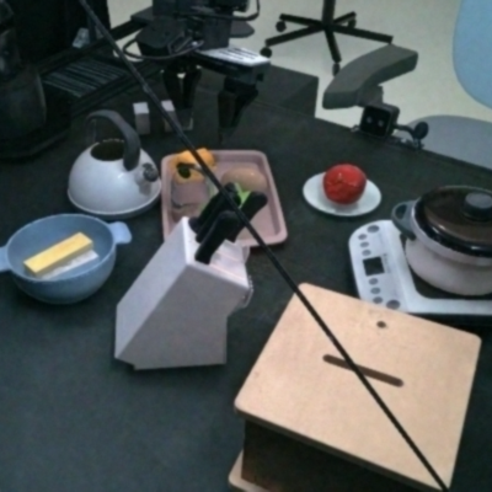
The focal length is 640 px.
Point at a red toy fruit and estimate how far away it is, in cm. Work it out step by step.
Pixel: (336, 187)
Edges: (323, 185), (366, 185)
Size in the image = 366 - 323 = 43 px
Real size ≈ 5.3 cm
Distance from the camera = focal length × real size / size in the image = 640 × 5.3 / 43 = 78.9 cm
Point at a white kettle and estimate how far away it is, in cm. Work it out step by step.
Pixel: (130, 174)
Edges: (105, 219), (131, 126)
Size in the image = √((131 - 105)² + (219 - 126)²) = 97 px
Real size ≈ 12.3 cm
Distance from the camera = focal length × real size / size in the image = 640 × 12.3 / 97 = 81.2 cm
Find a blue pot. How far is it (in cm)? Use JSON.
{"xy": [78, 285], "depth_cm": 66.8}
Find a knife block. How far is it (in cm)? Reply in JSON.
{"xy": [188, 295], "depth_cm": 56.7}
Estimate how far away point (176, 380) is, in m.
0.619
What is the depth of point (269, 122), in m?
1.015
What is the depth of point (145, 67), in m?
1.152
